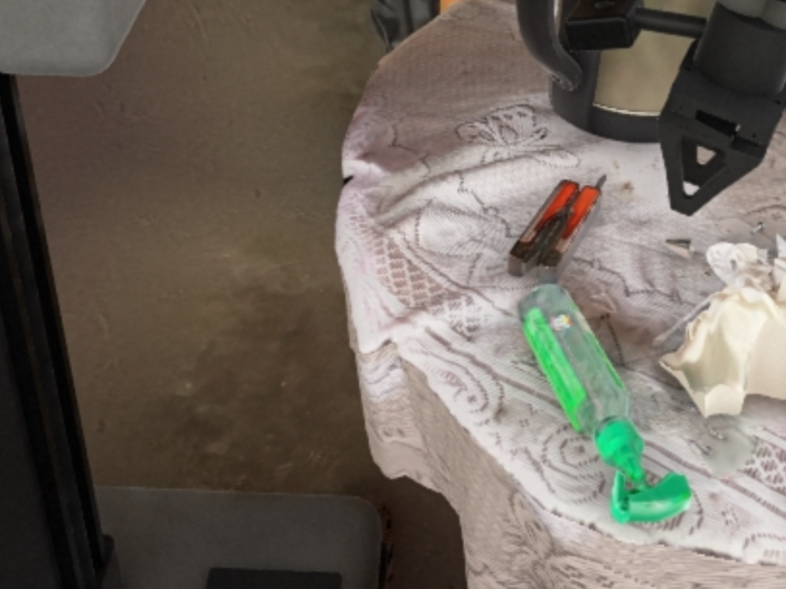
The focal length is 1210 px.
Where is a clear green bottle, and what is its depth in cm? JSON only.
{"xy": [576, 375], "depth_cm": 67.8}
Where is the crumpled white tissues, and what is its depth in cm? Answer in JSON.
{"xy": [729, 367], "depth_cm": 69.7}
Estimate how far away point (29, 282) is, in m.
1.008
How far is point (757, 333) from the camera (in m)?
0.688
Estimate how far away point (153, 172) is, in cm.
238.3
